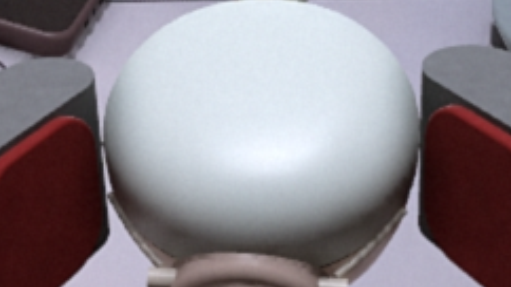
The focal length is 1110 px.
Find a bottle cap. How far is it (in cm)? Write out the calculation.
Position in the image: (252, 250)
Edges: (122, 65), (375, 259)
Apparent span = sqrt((375 - 122)^2 + (259 - 65)^2) = 319 px
True span: about 5.9 cm
Distance = focal length * true span / apparent span = 1110 * 5.9 / 319 = 20.5 cm
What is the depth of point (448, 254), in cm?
20.2
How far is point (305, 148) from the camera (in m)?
0.191
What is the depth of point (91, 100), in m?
0.203
